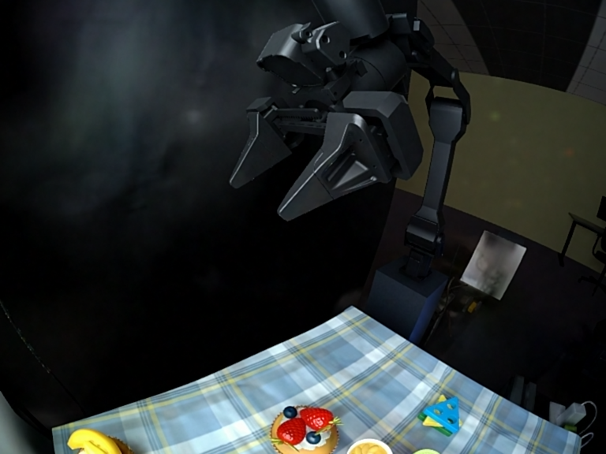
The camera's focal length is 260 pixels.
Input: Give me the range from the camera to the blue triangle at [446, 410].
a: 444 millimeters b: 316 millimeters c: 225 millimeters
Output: c
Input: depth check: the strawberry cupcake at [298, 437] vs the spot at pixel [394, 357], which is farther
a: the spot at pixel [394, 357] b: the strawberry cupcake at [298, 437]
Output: a
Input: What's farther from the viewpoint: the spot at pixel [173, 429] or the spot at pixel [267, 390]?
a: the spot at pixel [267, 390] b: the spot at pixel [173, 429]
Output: a
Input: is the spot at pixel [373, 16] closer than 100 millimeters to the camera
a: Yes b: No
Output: b
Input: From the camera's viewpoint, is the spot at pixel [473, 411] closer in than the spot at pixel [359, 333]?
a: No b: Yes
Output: b
